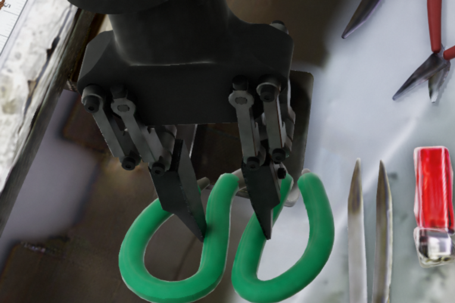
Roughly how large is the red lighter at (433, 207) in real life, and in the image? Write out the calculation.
Actual size ≈ 7.5 cm
Opposite edges: (428, 146), (438, 265)
Size in the image = √((438 − 428)² + (265 − 146)²) = 119 px
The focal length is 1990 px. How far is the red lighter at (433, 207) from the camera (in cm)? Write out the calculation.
Distance = focal length × actual size / size in the image = 1990 × 7.5 / 119 = 125.4 cm
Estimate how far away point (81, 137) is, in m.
1.210
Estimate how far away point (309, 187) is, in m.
0.954
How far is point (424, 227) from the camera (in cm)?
119.1
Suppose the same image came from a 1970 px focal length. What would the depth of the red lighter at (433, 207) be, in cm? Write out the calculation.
Distance = focal length × actual size / size in the image = 1970 × 7.5 / 119 = 124.2 cm
